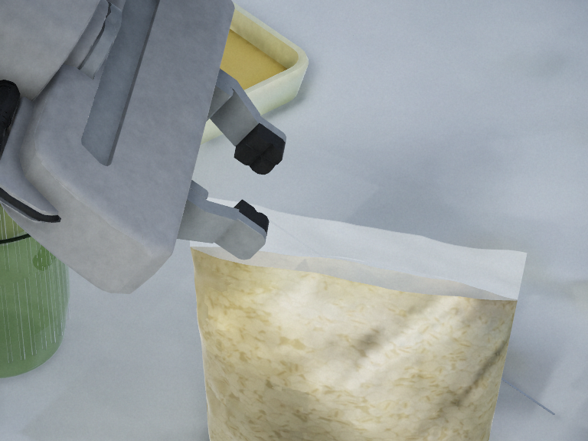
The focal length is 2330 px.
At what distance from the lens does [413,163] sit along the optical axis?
1.327 meters

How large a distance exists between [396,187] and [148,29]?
0.984 feet

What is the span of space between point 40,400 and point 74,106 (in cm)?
24.6

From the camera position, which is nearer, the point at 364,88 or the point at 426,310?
the point at 426,310

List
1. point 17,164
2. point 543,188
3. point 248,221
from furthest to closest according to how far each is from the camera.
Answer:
point 543,188 → point 248,221 → point 17,164

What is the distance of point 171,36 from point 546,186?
33.4 cm

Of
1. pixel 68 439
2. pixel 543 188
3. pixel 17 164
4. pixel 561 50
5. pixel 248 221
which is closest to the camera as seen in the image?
pixel 17 164

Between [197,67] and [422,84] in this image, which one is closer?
[197,67]

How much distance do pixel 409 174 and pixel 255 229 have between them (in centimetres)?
31.4

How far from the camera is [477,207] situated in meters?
1.295

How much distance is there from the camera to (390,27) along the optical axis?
1.437 m

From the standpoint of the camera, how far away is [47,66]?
38.33 inches

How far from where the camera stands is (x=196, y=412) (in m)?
1.165

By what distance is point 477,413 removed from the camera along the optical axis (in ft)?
3.559

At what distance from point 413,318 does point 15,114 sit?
8.50 inches

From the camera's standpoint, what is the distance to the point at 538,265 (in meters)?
1.255

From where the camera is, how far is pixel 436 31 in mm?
1433

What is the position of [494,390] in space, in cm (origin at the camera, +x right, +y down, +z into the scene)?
(9.3, 7.9, 108.4)

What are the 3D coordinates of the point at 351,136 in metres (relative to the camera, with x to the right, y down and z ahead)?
(0.033, -0.049, 1.348)

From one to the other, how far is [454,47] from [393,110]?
0.076 metres

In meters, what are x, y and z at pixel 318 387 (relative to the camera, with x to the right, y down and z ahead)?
(0.011, 0.077, 1.073)

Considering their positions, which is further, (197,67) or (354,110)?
(354,110)

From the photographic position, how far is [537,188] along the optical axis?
4.293 feet
